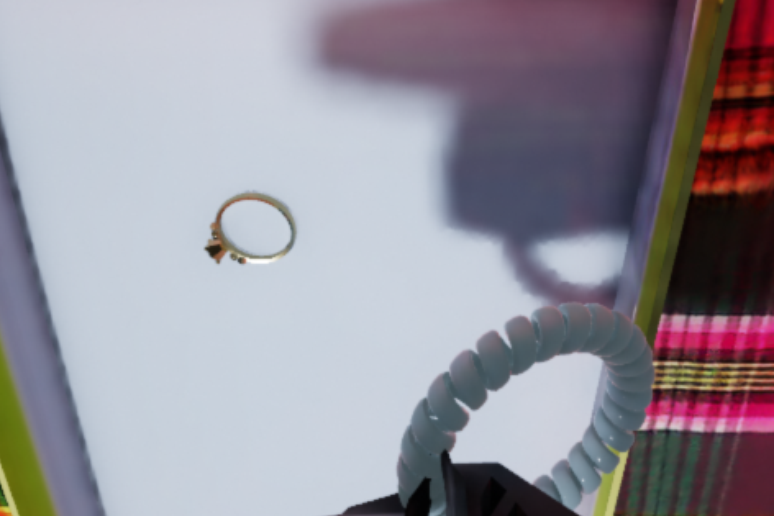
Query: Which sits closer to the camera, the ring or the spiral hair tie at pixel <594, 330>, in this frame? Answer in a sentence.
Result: Out of the ring and the spiral hair tie at pixel <594, 330>, closest to the camera is the spiral hair tie.
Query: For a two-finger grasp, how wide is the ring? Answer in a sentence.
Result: The span of the ring from edge to edge is 2.1 cm.
